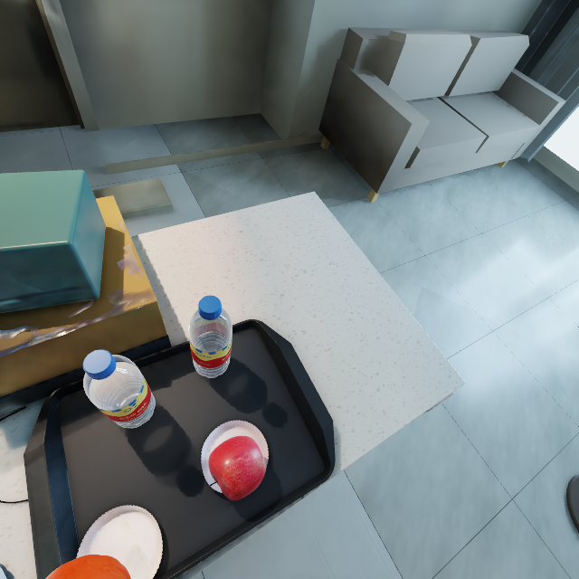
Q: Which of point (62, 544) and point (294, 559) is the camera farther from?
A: point (294, 559)
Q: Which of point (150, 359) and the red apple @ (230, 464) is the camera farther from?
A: point (150, 359)
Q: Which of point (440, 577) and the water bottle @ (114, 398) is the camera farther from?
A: point (440, 577)
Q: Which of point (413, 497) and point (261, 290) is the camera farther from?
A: point (413, 497)
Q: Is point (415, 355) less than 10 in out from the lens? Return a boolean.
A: false
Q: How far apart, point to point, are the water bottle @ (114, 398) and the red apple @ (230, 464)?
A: 6.9 in
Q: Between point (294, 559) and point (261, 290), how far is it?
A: 40.7 in
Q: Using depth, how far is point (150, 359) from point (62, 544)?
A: 10.2 in
